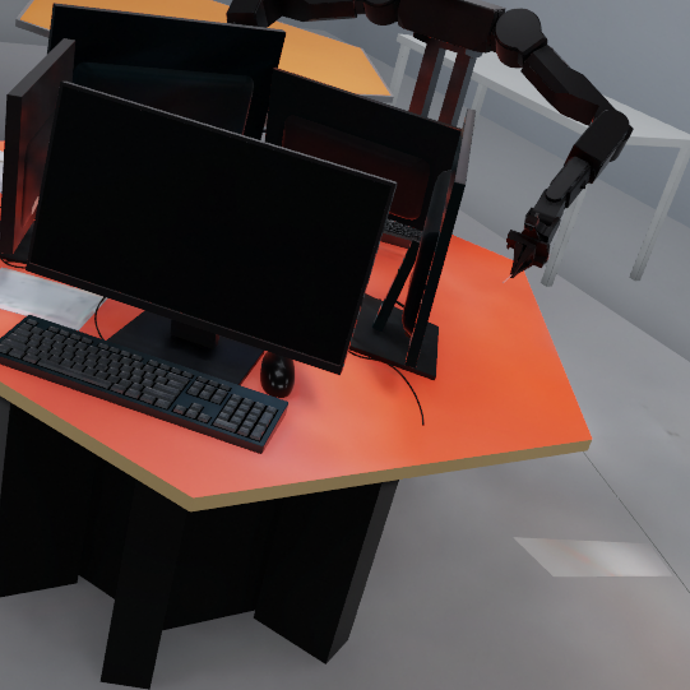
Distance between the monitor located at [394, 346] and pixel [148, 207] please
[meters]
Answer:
0.58 metres
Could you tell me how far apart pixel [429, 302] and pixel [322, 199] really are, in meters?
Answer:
0.25 metres
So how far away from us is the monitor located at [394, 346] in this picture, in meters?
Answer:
1.95 metres
